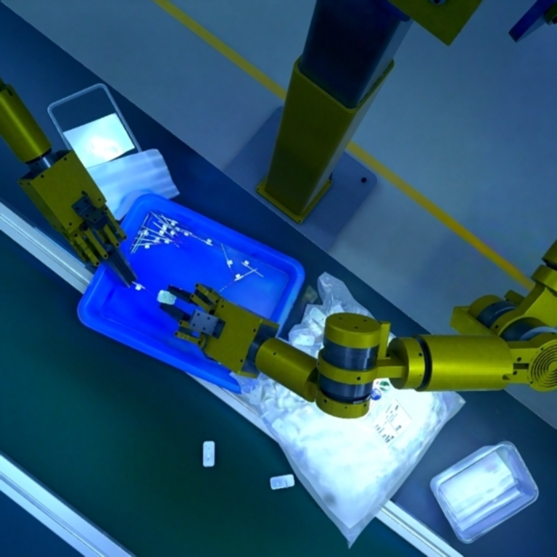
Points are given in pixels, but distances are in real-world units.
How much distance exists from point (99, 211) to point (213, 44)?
1.280 metres

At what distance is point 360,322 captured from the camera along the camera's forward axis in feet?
1.778

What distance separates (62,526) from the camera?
823 millimetres

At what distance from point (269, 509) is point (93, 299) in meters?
0.487

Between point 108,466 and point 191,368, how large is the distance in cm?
22.6

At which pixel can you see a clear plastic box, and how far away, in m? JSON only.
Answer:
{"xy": [503, 447], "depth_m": 0.886}

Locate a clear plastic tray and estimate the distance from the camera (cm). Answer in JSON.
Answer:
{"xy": [91, 100], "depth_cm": 95.0}

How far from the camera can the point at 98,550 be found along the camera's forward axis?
2.731 feet

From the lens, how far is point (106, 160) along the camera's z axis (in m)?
0.927

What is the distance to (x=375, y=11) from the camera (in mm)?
738

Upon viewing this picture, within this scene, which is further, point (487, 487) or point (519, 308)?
point (487, 487)

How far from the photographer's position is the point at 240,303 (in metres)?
0.915

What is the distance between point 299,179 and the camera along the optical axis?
1.406 metres

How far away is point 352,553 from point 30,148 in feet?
2.779

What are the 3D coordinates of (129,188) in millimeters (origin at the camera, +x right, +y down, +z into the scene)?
(-282, -169, 929)

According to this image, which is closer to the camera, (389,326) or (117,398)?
(389,326)

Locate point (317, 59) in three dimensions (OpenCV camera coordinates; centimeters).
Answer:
(7.3, -41.0, 92.1)

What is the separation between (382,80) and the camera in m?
1.003
